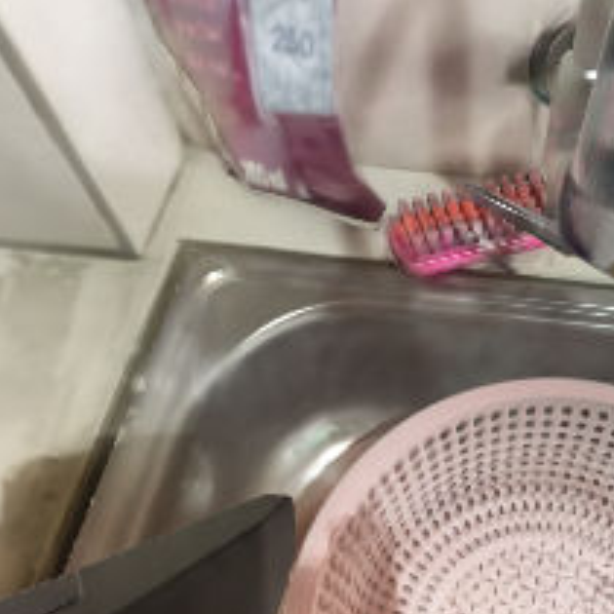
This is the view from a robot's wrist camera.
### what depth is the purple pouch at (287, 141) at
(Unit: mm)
~434 millimeters

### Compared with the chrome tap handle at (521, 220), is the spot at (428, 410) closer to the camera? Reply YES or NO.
NO

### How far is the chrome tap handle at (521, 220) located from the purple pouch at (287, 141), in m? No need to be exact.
~0.18 meters

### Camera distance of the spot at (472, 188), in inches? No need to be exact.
~11 inches

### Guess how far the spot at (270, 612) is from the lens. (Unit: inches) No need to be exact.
~4 inches

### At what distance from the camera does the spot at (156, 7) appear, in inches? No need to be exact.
~17 inches

